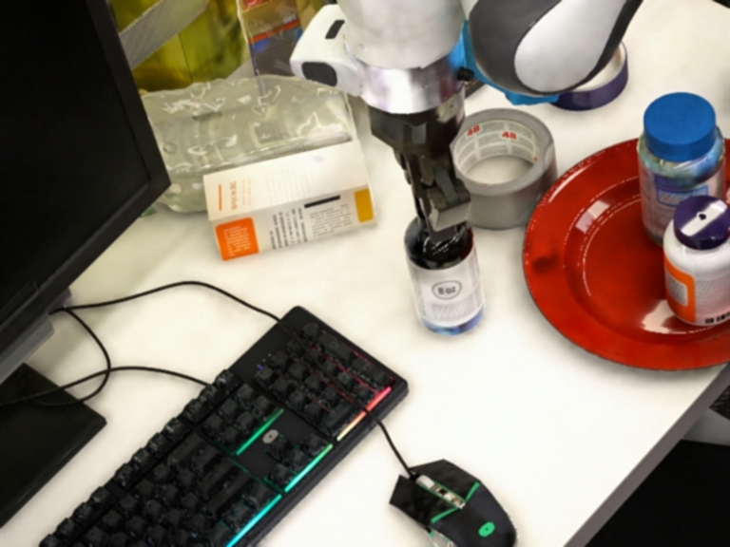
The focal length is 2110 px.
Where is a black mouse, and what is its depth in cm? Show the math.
Location: (445, 496)
Edge pixels: (429, 540), (482, 483)
Apparent size = sqrt((482 - 429)^2 + (540 - 483)^2) = 78 px
Actual size: about 6.2 cm
Depth = focal length * actual size / apparent size = 2110 * 6.2 / 78 = 167.7 cm
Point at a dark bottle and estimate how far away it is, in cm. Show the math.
Location: (433, 271)
Edge pixels: (410, 279), (478, 268)
Apparent size = sqrt((478 - 410)^2 + (279 - 268)^2) = 69 px
Actual size: about 5.8 cm
Depth = focal length * actual size / apparent size = 2110 * 5.8 / 69 = 177.4 cm
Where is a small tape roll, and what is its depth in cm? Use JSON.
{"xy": [593, 99], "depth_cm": 192.9}
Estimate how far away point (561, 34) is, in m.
1.42
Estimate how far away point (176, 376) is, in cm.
182.1
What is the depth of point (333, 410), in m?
1.74
